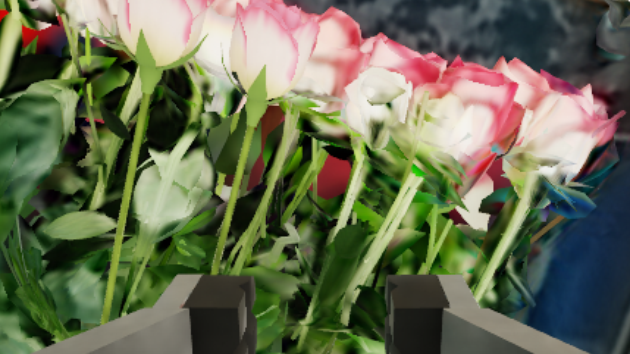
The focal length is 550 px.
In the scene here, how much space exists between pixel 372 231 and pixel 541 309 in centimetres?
12.1

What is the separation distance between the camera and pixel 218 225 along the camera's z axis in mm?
353

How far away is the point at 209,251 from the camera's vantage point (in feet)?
0.988

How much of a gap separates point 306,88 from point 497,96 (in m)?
0.091

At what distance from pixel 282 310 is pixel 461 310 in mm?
248

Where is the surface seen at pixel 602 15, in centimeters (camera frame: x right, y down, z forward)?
(18.5, -10.4, 34.7)

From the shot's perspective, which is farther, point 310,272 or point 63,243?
point 63,243

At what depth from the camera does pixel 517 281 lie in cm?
33.3

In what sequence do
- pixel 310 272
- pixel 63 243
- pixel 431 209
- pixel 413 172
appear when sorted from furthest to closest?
pixel 63 243
pixel 310 272
pixel 431 209
pixel 413 172

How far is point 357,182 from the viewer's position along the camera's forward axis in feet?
0.977

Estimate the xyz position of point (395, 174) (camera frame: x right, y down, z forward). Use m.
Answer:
(0.042, -0.001, 0.281)

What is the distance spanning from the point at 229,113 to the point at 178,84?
0.099 feet

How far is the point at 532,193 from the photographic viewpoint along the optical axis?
304mm

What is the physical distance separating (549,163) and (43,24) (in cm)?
29.8

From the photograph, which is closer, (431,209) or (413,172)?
(413,172)

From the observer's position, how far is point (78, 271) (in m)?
0.331

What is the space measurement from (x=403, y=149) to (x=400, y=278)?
0.563 feet

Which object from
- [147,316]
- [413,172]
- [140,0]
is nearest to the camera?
[147,316]

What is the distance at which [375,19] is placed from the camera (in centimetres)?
36.7

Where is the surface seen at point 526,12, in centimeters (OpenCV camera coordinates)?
(14.2, -11.0, 36.4)

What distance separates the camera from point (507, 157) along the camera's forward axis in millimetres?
290

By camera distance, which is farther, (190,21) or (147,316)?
(190,21)

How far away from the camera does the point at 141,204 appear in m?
0.297
